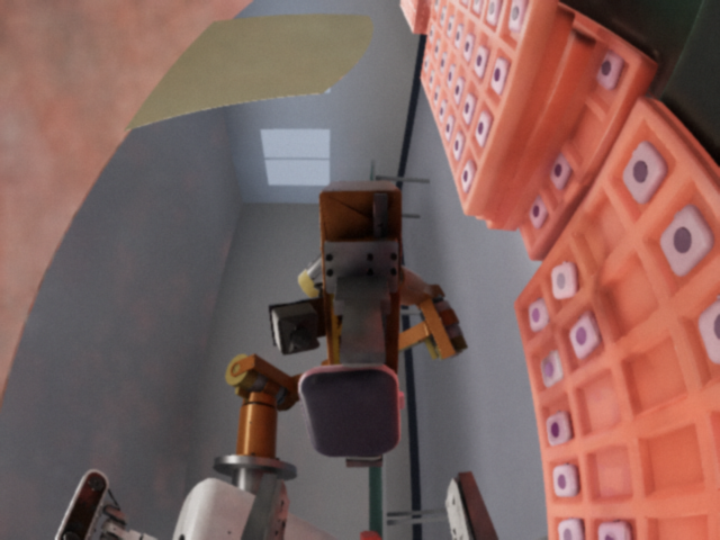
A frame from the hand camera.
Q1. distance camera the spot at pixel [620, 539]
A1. approx. 0.178 metres

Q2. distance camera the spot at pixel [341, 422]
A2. approx. 0.127 metres

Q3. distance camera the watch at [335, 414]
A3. approx. 0.125 metres

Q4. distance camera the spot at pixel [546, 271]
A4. approx. 0.377 metres

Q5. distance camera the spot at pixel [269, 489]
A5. approx. 0.089 metres

